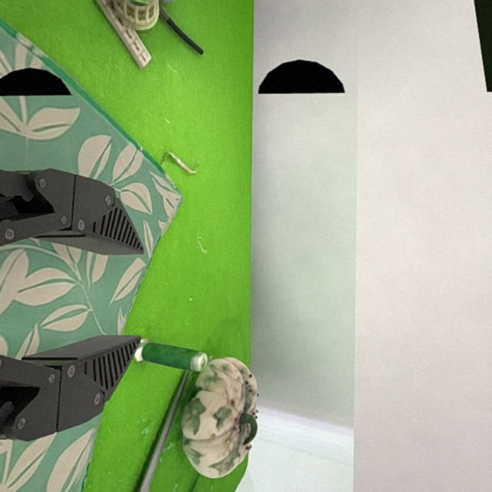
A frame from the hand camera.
Q1. The cream floral pincushion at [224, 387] — how far ahead of the fingertips along the approach axis?
A1. For the fingertips to be even with the cream floral pincushion, the arm must advance 16.8 centimetres.

Q2. Required end-effector translation to the green thread spool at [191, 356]?
A2. In gripper coordinates, the offset from the fingertips to the green thread spool is 2.9 centimetres right, 5.1 centimetres down and 6.9 centimetres forward.

Q3. Which gripper-frame move puts the fingers right at point [184, 84]?
A3. To land the fingertips on point [184, 84], translate the gripper 0.5 centimetres right, 22.4 centimetres up and 11.0 centimetres forward.

Q4. the depth at the cream measuring tape?
A4. In this image, the depth of the cream measuring tape is roughly 25.8 centimetres.

Q5. What left-right shift would put the TCP in line with the cream floral pincushion?
A5. Measured left/right from the fingertips, the cream floral pincushion sits 4.5 centimetres right.

Q6. from the fingertips, is the dark cord under 11 centimetres away
Answer yes or no.
A6. no

Q7. Would the hand remain short of point [200, 65] following a 6 centimetres forward move along its axis? Answer yes or no.
A7. yes

Q8. How far left or right of the fingertips is point [200, 65]?
A8. The off-center distance of point [200, 65] from the gripper centerline is 1.7 centimetres right.

